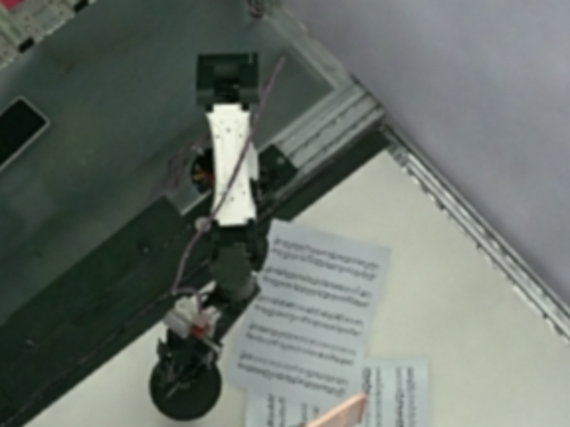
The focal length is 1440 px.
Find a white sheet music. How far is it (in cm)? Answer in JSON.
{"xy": [319, 358], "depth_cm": 237.7}
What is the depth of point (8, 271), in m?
2.408
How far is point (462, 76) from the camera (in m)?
2.159
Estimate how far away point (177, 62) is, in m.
2.550
